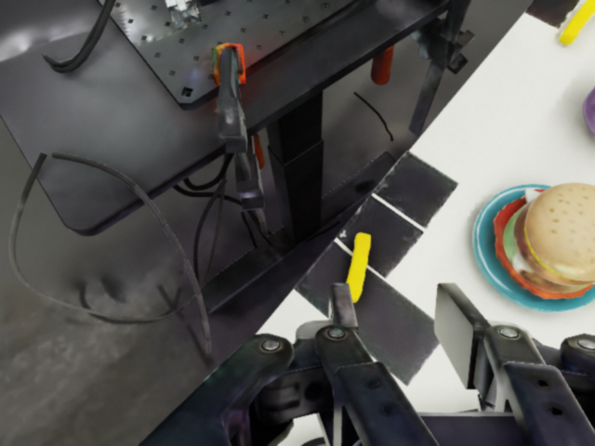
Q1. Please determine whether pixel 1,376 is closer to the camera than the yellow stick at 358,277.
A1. No.

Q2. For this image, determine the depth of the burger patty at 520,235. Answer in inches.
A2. 11.7 inches.

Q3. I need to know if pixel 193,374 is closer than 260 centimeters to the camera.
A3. Yes.

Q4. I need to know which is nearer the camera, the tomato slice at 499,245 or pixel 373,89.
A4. The tomato slice at 499,245.

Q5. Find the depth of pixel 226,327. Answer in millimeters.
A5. 1107 millimeters.

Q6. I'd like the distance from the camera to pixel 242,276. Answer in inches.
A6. 42.0 inches.

